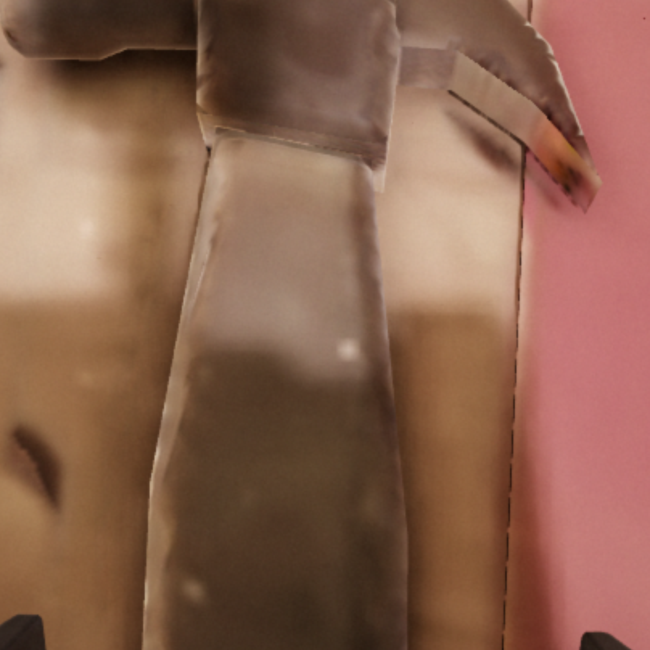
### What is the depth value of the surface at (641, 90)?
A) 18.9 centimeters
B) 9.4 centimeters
A

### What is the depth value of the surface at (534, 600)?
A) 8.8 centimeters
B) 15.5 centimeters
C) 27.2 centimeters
B

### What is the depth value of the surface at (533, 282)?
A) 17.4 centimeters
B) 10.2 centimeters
A

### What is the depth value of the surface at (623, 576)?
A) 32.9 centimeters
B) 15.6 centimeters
B

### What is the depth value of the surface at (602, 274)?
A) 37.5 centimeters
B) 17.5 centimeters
B

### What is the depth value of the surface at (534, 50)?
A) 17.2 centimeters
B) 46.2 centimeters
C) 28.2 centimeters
A

